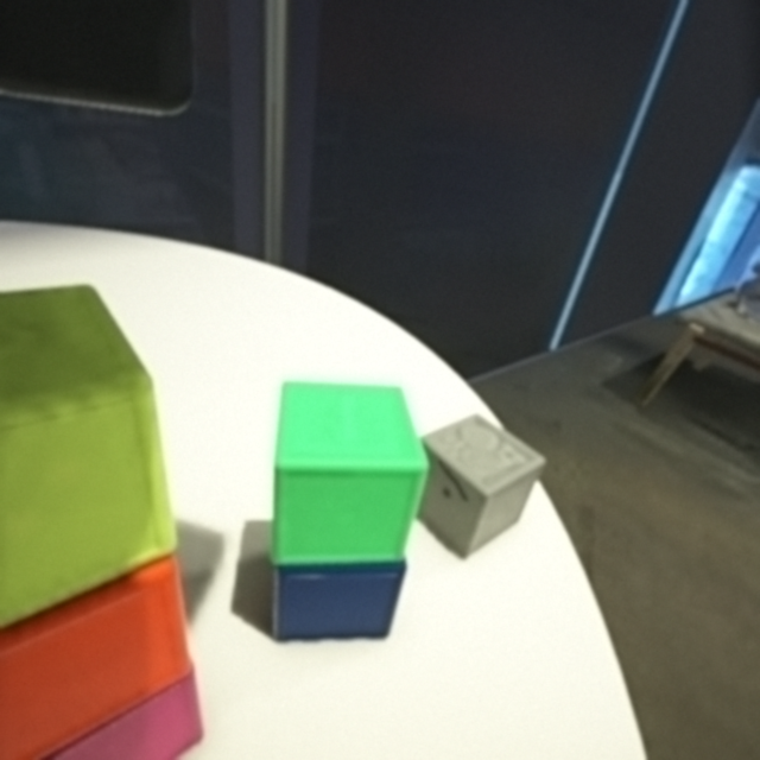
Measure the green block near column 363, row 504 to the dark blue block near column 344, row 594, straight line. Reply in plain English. The Euclidean distance from the green block near column 363, row 504 to the dark blue block near column 344, row 594 measures 2.0in.
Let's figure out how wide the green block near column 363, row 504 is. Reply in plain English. The true width of the green block near column 363, row 504 is 2.0in.
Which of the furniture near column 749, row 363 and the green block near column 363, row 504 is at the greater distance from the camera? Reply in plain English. Checking the furniture near column 749, row 363 against the green block near column 363, row 504, the farther from the camera turns out to be the furniture.
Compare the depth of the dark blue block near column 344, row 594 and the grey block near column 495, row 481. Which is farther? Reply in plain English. Of the two, the dark blue block near column 344, row 594 and the grey block near column 495, row 481, the farther is the grey block.
